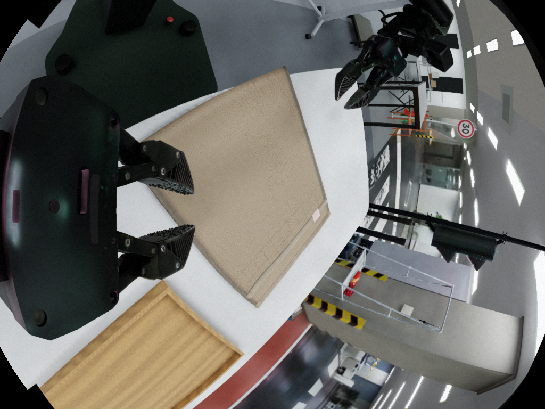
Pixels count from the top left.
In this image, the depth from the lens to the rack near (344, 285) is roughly 71.8 inches.
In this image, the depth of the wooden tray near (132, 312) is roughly 9.2 inches.
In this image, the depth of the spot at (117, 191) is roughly 8.5 inches.
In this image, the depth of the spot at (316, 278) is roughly 25.2 inches.
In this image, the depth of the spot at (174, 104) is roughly 25.3 inches.
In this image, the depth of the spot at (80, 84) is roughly 15.2 inches.
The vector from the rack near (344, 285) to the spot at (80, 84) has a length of 87.8 inches.
